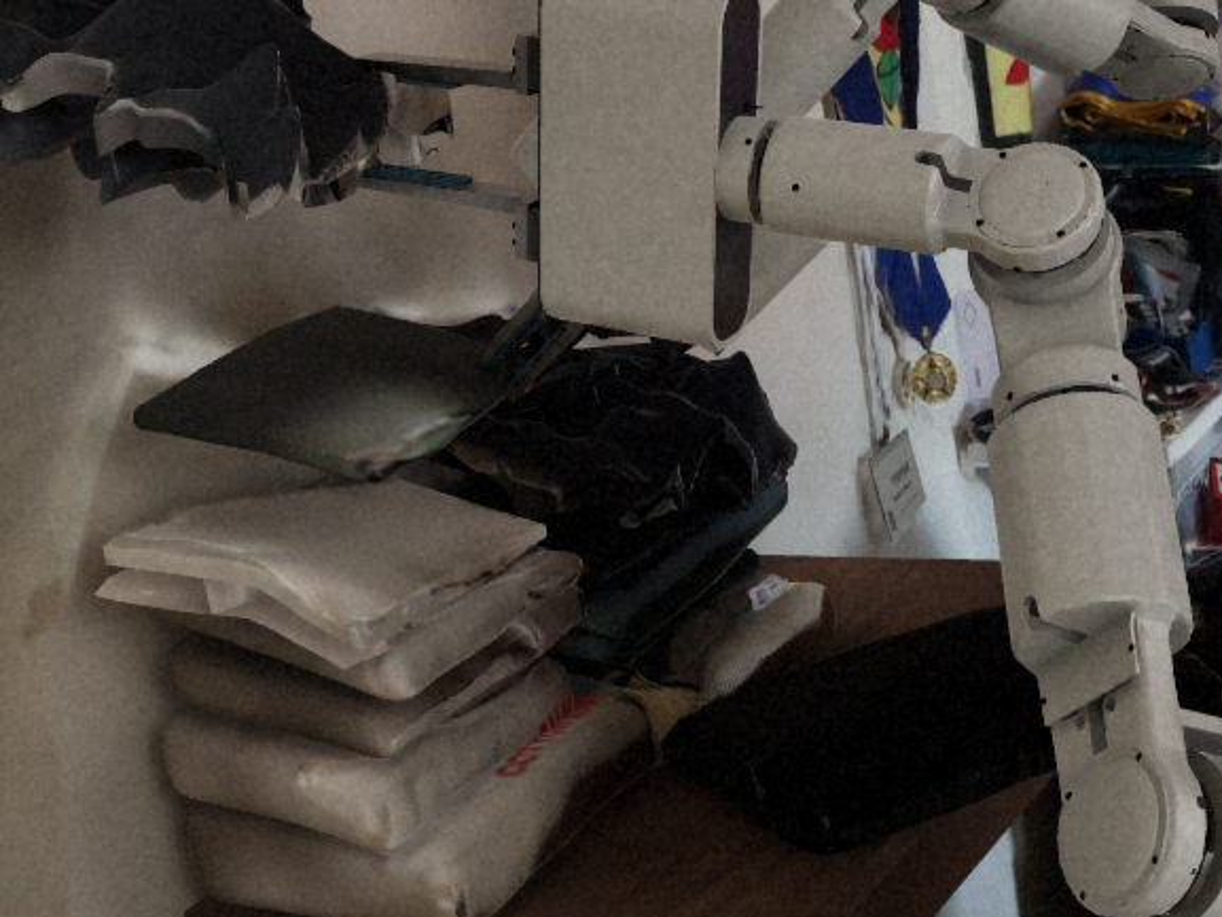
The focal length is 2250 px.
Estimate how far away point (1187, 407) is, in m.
2.219
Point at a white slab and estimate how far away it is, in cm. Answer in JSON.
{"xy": [1178, 447], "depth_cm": 213.0}
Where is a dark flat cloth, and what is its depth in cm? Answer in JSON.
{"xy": [369, 397], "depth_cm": 120.7}
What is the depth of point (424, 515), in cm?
130.1
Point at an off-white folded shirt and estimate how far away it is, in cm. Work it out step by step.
Position in the image: (344, 545)
Edge pixels: (124, 601), (518, 556)
Span in pixels = √((518 - 124)² + (601 - 556)²) = 397 px
True span ≈ 22.4 cm
Depth = focal length × true span / span in pixels = 2250 × 22.4 / 397 = 127.0 cm
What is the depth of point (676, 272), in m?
1.001
